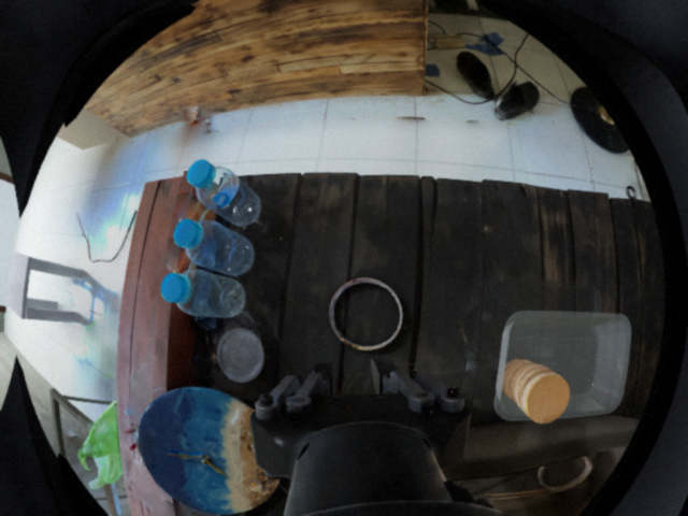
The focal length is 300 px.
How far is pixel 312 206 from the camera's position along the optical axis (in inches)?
15.45

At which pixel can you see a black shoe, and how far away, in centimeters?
(525, 100), 103.1 centimeters

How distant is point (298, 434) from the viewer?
0.095m

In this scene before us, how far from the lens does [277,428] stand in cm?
10.0

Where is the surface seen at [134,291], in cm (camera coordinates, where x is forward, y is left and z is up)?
(41.6, 34.9, -5.7)

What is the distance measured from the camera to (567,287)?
0.305 m

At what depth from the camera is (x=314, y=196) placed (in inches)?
15.55

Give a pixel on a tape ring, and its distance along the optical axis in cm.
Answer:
(374,347), 32.4 cm

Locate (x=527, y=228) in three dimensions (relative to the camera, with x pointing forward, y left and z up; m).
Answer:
(0.330, -0.231, 0.037)

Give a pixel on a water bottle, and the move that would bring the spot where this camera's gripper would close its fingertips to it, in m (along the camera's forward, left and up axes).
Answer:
[204, 237], offset (0.074, 0.156, 0.104)

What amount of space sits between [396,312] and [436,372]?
8.8 centimetres

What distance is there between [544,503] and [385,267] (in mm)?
409

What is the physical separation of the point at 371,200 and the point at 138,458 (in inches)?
23.07

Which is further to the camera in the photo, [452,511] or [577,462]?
[577,462]

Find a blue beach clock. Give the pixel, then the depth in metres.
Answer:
(175, 429), 0.301 metres

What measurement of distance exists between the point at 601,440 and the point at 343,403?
0.273 metres

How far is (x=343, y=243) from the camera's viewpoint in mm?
374

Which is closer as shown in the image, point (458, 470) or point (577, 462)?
point (458, 470)

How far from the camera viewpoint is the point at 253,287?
1.273 ft

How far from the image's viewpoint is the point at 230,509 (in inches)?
11.50
